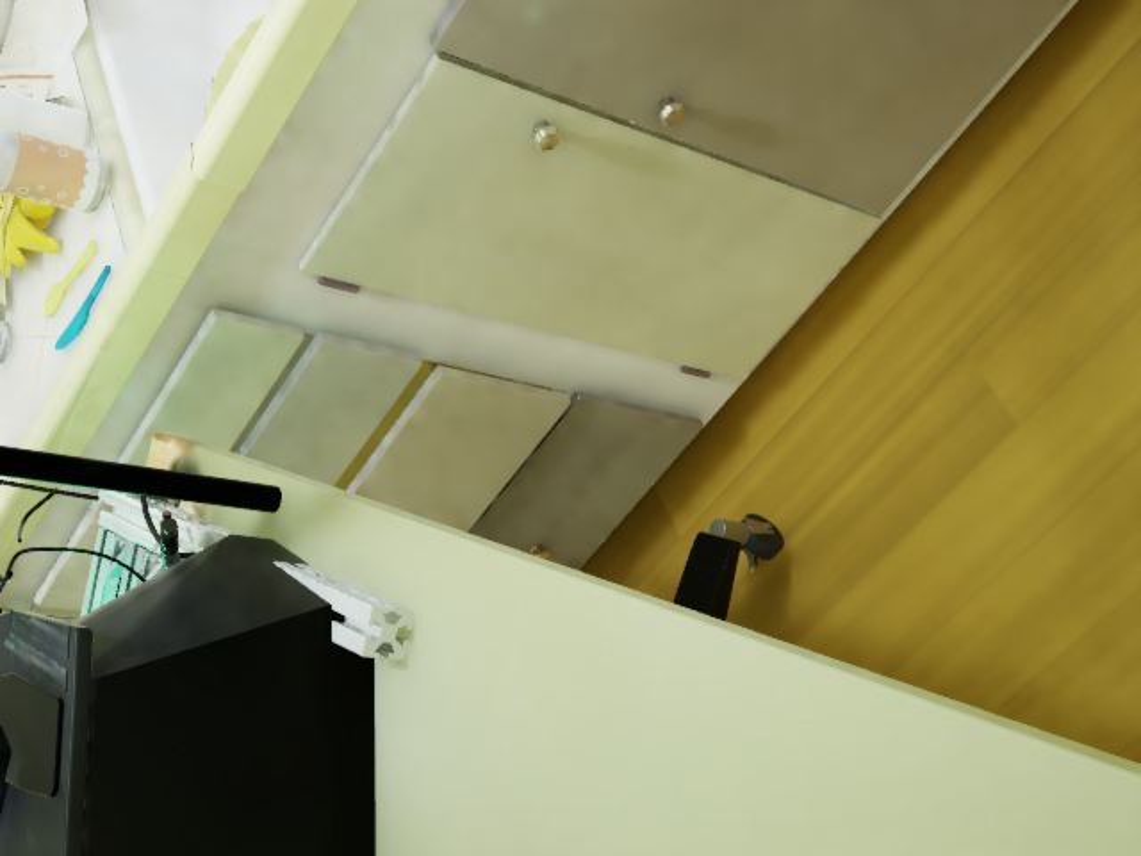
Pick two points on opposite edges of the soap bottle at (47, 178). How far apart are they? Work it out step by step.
Real size: about 6.5 cm
Edges: (42, 203), (57, 142)
Size in pixels = sqrt((57 - 42)^2 + (203 - 142)^2) = 63 px
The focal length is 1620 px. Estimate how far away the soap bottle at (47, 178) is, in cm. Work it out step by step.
Depth = focal length * real size / size in pixels = 1620 * 6.5 / 63 = 167.1 cm
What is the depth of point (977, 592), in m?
1.899
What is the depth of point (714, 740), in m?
0.965
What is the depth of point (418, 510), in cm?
205.0
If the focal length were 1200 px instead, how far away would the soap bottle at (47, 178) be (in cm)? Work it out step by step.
Depth = focal length * real size / size in pixels = 1200 * 6.5 / 63 = 123.8 cm
